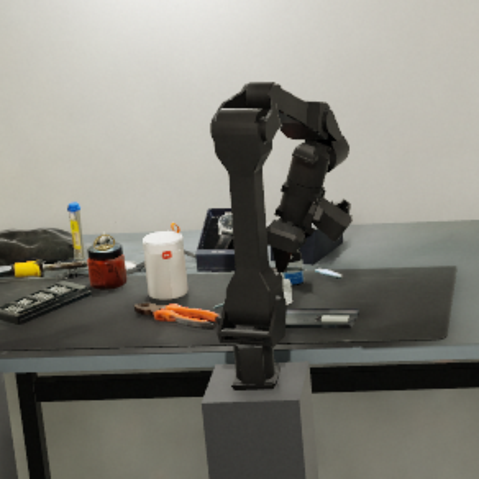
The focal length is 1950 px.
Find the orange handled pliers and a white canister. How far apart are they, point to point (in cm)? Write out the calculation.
Orange handled pliers: pixel (164, 312), depth ~ 306.3 cm
White canister: pixel (169, 268), depth ~ 314.2 cm
Difference across the image ~ 6.9 cm
Depth difference = 314.2 - 306.3 = 7.9 cm
Straight-line distance = sqrt(difference across the image**2 + depth difference**2) = sqrt(6.9**2 + 7.9**2) = 10.5 cm
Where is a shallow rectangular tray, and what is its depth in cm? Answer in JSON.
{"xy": [305, 315], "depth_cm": 305.5}
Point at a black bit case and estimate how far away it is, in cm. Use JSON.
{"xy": [38, 304], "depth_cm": 313.3}
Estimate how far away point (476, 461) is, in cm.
363.8
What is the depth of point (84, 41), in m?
3.39
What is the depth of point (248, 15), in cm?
336.4
